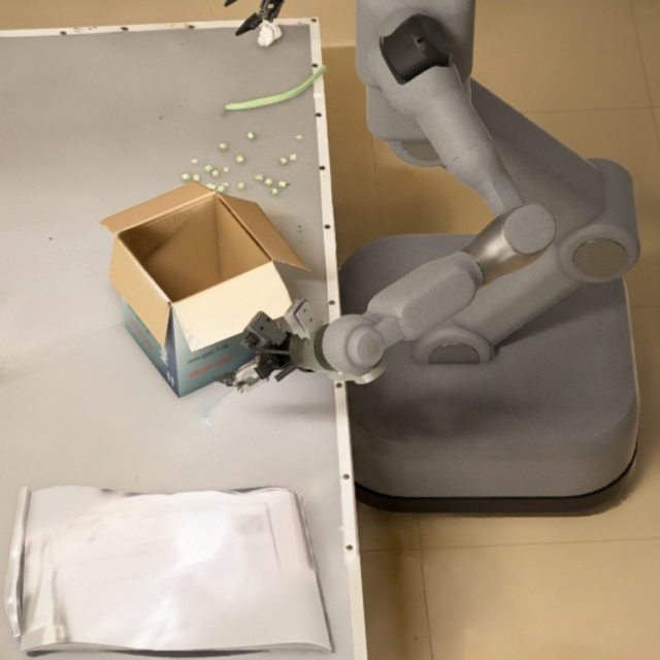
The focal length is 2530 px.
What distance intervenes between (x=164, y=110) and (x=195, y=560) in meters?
1.150

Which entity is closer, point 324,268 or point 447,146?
point 447,146

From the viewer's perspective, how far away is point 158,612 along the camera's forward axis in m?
4.071

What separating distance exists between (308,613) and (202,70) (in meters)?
1.372

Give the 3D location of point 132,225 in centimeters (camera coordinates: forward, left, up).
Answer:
(441.0, 34.4, 18.2)

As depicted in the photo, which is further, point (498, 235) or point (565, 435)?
point (565, 435)

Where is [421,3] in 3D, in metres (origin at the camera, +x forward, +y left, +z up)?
(4.150, -0.150, 0.535)

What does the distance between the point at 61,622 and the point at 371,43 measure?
1081 millimetres

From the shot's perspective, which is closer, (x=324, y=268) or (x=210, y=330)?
(x=210, y=330)

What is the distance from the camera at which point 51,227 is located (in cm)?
473.9

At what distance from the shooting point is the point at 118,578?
13.513ft

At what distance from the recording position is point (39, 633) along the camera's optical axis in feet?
13.285

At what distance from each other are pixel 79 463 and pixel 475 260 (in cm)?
80.7

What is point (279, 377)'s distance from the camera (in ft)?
13.121

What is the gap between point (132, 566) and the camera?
4135mm

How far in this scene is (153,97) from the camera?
498.2 cm

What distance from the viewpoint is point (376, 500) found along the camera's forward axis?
4.890m
